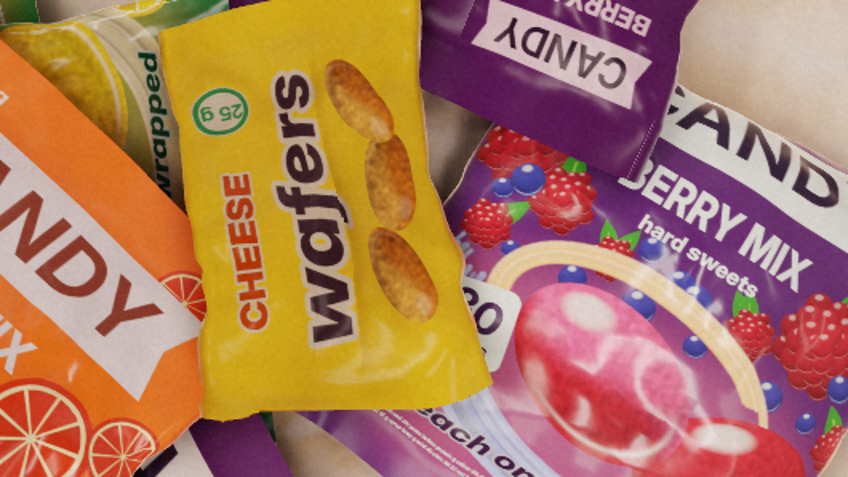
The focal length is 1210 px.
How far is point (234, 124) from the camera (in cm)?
31.1
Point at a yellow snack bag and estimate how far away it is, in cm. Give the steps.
Location: (314, 136)
Endpoints: (190, 219), (438, 192)
Apparent size = √((438 − 190)² + (219 − 192)²) = 249 px
Actual size ≈ 6.3 cm
Distance = focal length × actual size ÷ apparent size = 1210 × 6.3 ÷ 249 = 30.6 cm
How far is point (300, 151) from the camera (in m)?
0.305
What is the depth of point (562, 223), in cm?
31.0
